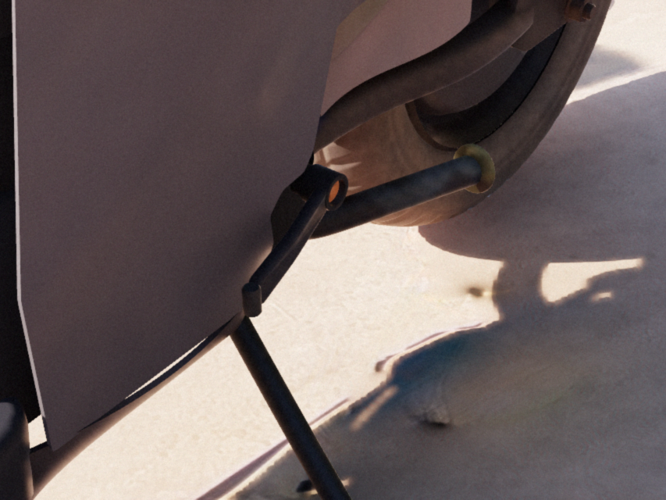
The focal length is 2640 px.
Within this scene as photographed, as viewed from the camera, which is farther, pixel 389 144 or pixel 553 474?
pixel 389 144

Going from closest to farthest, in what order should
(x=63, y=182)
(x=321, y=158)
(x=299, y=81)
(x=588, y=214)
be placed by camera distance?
1. (x=63, y=182)
2. (x=299, y=81)
3. (x=321, y=158)
4. (x=588, y=214)

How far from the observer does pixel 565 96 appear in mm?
2145

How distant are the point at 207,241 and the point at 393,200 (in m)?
0.264

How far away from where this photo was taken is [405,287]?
2.009 m

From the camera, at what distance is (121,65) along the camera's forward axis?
4.783ft

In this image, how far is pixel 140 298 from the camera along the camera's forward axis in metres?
1.567

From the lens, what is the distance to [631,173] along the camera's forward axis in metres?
2.111

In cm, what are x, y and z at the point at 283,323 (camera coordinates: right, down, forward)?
(-3.8, 5.6, 198.8)

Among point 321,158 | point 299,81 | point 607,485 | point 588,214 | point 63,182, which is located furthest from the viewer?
point 588,214

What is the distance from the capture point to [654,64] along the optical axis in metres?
2.270

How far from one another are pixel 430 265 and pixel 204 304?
0.425 meters

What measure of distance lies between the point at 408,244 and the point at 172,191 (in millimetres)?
548

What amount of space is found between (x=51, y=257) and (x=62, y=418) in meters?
0.121

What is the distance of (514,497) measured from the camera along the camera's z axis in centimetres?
174.5

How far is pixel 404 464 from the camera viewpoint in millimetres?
1798

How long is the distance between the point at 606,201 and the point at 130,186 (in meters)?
0.663

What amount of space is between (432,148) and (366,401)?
22.9 centimetres

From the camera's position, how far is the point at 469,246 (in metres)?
2.050

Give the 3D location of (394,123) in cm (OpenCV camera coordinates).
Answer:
(4.5, -9.2, 192.3)

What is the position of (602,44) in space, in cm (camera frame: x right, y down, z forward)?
(23.6, -18.0, 231.6)

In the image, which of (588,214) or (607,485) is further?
(588,214)

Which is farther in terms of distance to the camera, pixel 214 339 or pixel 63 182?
pixel 214 339
